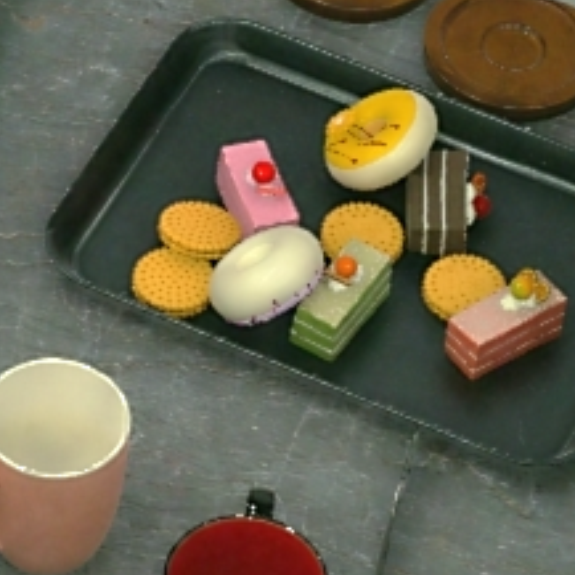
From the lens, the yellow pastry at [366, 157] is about 3.0 m away.
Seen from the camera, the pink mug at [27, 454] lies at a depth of 2.8 m.
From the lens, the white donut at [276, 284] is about 2.9 m away.
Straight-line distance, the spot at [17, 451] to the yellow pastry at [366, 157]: 0.3 m.
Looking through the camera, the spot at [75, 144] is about 3.0 m away.
